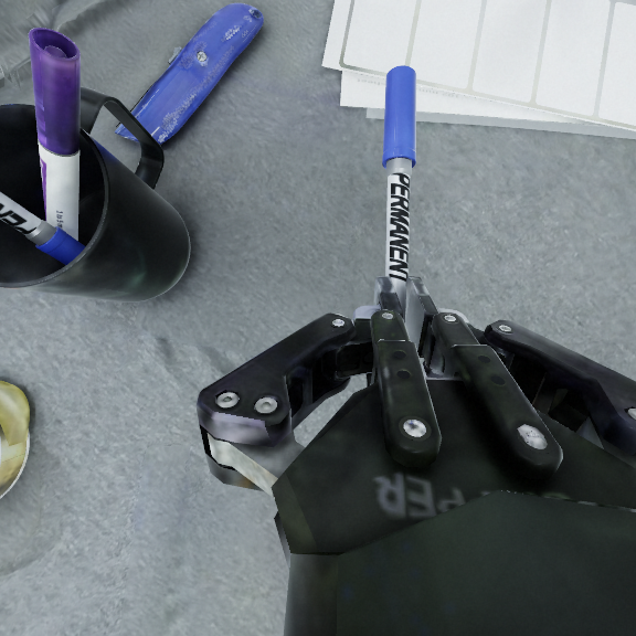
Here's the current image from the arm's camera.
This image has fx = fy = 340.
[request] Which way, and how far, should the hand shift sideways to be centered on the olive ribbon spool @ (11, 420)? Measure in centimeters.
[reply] 25.4 to the left
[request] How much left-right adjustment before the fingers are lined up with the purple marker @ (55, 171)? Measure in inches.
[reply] 6.2 to the left
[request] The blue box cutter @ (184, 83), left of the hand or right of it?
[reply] left
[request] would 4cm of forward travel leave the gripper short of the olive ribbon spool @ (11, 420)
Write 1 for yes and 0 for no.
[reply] 0
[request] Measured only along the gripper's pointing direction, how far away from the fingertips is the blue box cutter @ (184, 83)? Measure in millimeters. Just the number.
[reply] 152
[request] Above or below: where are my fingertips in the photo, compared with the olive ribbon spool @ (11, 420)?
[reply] above
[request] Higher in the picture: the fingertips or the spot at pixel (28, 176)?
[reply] the spot at pixel (28, 176)
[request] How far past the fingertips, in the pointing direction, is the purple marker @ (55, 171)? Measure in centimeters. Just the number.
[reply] 1.8
